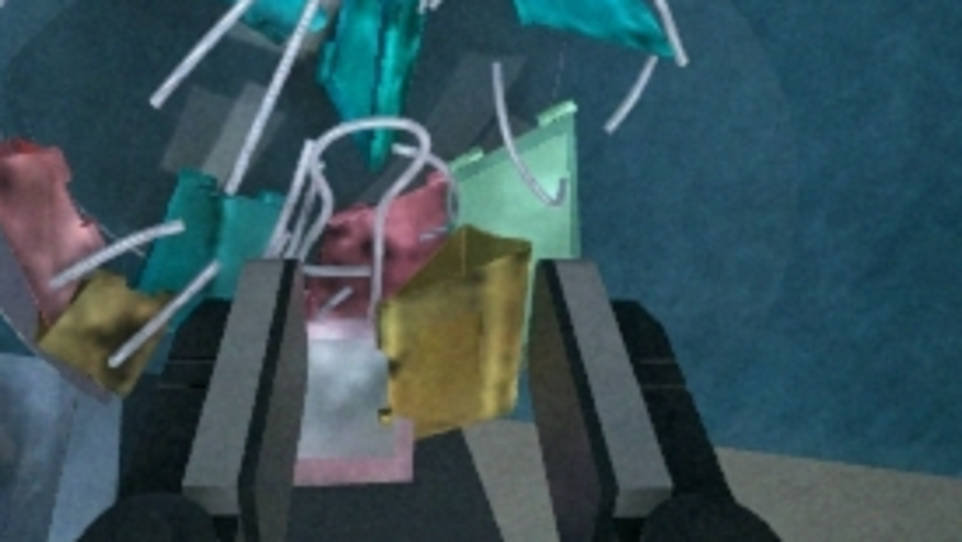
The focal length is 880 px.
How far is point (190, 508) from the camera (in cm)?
7.7
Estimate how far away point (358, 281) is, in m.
0.17
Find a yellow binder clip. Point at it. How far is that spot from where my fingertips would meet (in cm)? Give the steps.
Where the fingertips would meet: at (419, 343), depth ~ 11.2 cm
Yellow binder clip: at (481, 281), depth ~ 12.4 cm
Ahead = object depth - fingertip depth = 12.4 - 11.2 = 1.2 cm
Right of the fingertips ~ 0.9 cm
Down from the fingertips ~ -0.6 cm
Straight-line distance = sqrt(ahead**2 + right**2 + down**2) = sqrt(1.2**2 + 0.9**2 + (-0.6)**2) = 1.6 cm
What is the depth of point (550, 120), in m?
0.15
